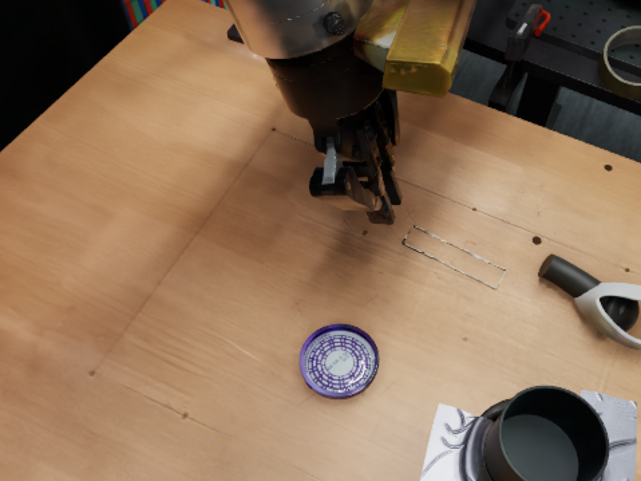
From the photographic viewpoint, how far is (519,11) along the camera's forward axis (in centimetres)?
80.1

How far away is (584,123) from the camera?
1863mm

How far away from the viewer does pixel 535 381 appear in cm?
51.5

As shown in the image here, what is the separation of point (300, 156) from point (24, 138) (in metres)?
0.278

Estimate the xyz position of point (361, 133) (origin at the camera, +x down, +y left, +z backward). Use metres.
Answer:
(-0.074, -0.031, -0.444)

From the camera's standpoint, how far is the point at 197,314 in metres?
0.567

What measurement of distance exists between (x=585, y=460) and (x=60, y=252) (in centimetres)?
48.9

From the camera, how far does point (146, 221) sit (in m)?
0.627

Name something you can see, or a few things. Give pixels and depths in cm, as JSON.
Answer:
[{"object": "black cup", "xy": [592, 438], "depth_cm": 44.2}]

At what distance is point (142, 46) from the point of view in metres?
0.770

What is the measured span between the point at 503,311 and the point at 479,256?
6.0cm

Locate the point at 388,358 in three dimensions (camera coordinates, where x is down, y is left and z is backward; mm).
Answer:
(102, -60, -534)

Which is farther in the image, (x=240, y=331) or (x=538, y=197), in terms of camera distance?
(x=538, y=197)

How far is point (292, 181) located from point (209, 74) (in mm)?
182

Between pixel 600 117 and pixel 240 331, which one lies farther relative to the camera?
pixel 600 117

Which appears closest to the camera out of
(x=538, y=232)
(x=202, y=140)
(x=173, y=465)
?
(x=173, y=465)

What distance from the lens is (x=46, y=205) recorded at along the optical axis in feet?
2.105

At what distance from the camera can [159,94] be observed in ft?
2.377
